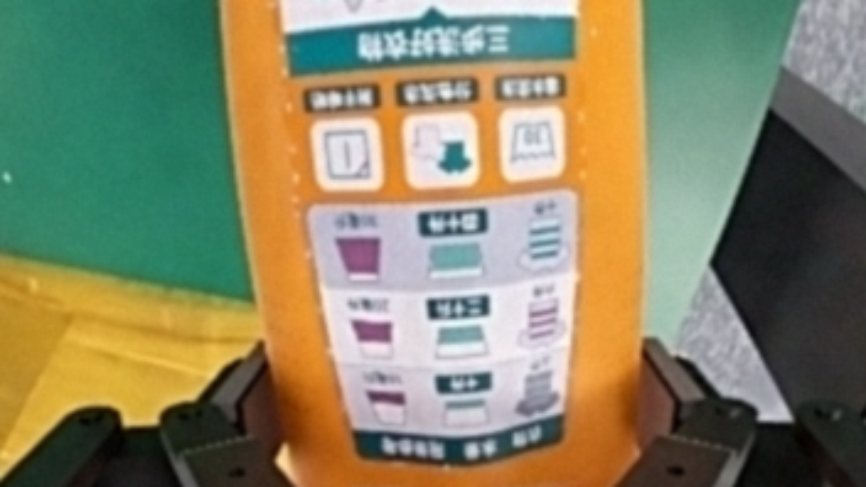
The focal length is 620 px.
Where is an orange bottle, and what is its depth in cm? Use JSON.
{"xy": [367, 1], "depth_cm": 9.5}
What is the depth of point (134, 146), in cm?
27.3
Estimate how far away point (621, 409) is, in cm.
12.3
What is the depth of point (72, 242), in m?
0.30
